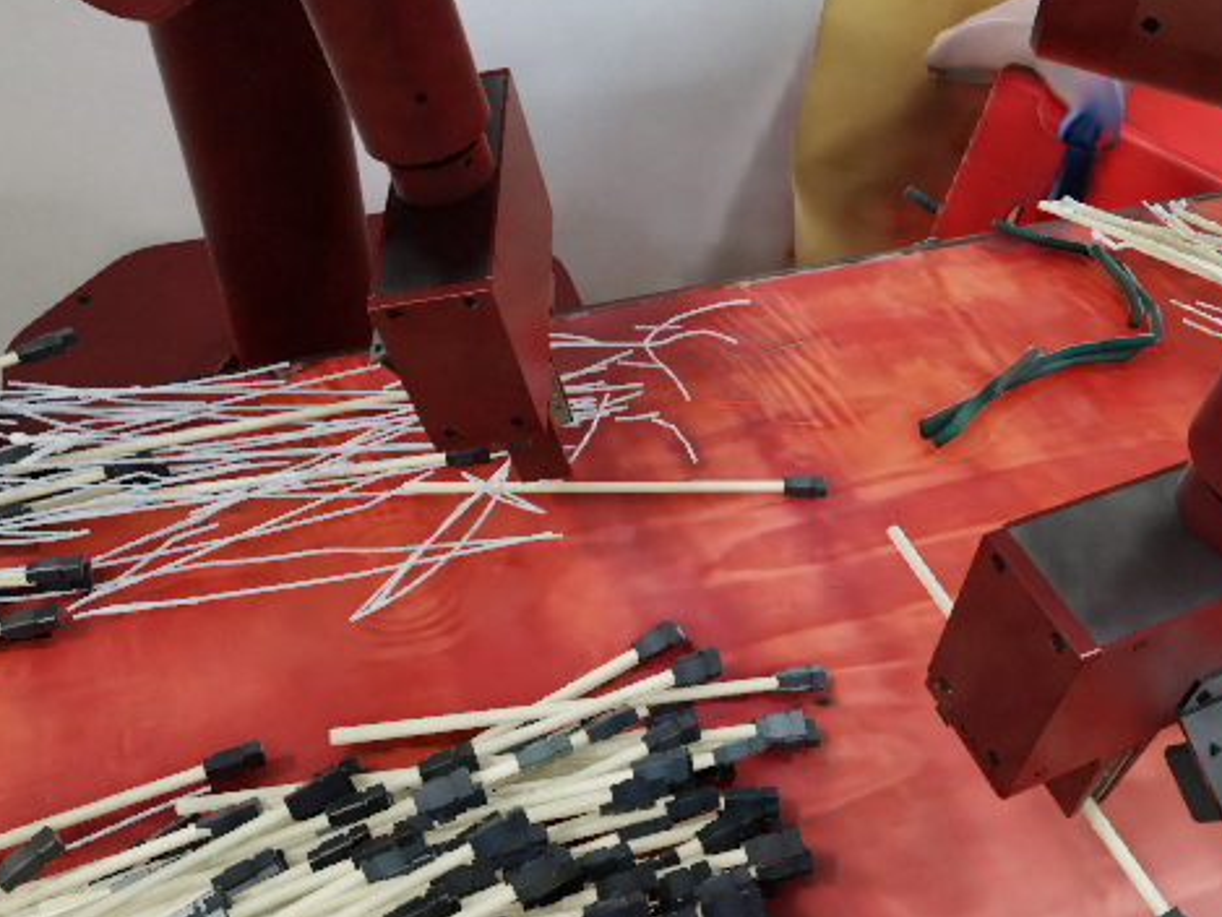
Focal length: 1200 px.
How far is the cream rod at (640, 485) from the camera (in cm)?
58.1
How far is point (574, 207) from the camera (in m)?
1.48
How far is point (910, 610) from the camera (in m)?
0.55
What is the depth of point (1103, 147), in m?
1.16
